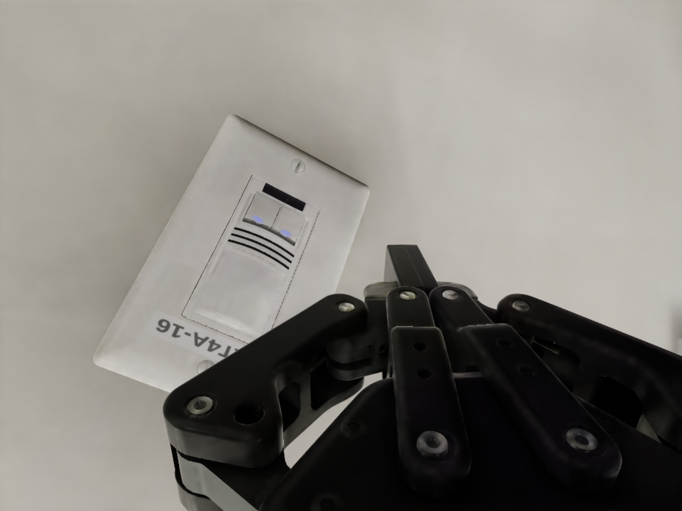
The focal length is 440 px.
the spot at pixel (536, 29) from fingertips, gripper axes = Right by 5.0 inches, up by 3.5 inches and forward by 7.7 inches.
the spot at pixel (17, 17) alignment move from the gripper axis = Left by 6.1 inches and up by 3.5 inches.
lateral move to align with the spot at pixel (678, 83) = Right by 10.6 inches.
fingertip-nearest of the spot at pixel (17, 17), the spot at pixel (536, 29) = The spot at pixel (17, 17).
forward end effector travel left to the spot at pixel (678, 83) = 8.9 inches.
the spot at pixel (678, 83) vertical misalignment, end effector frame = Up by 2.0 inches.
